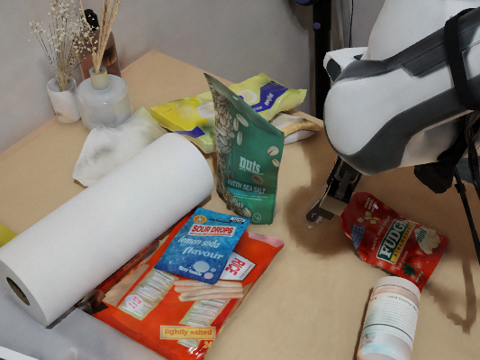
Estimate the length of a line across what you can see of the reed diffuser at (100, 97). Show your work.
Physical size ≈ 8.3 cm
Endpoints: (77, 102), (129, 92)
Apparent size = √((129 − 77)² + (102 − 92)²) = 53 px
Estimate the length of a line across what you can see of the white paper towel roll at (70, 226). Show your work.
Physical size ≈ 28.8 cm
Endpoints: (1, 283), (182, 136)
Apparent size = √((182 − 1)² + (283 − 136)²) = 233 px
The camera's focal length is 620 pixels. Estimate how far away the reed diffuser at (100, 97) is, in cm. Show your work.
Depth = focal length × physical size / apparent size = 620 × 8.3 / 53 = 97.1 cm
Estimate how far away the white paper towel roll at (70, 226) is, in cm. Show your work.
Depth = focal length × physical size / apparent size = 620 × 28.8 / 233 = 76.6 cm
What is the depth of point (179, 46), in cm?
127.9
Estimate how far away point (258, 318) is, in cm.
76.5
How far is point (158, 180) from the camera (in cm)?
79.5
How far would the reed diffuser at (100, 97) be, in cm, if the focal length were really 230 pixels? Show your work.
Depth = focal length × physical size / apparent size = 230 × 8.3 / 53 = 36.0 cm
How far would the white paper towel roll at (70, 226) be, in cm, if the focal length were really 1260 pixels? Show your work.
Depth = focal length × physical size / apparent size = 1260 × 28.8 / 233 = 155.7 cm
